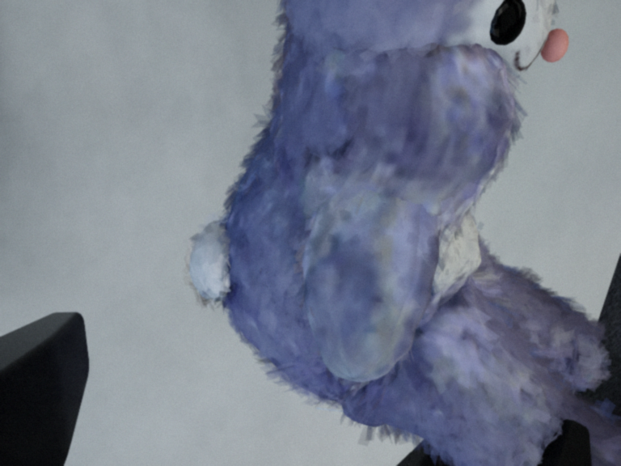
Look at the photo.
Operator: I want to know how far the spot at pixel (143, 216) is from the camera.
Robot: Roughly 40.7 cm.
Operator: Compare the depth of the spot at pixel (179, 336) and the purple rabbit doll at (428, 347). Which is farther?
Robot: Looks like the spot at pixel (179, 336).
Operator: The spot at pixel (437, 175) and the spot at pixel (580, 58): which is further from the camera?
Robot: Farther: the spot at pixel (580, 58)
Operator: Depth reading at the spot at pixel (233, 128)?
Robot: 40.6 cm or so.
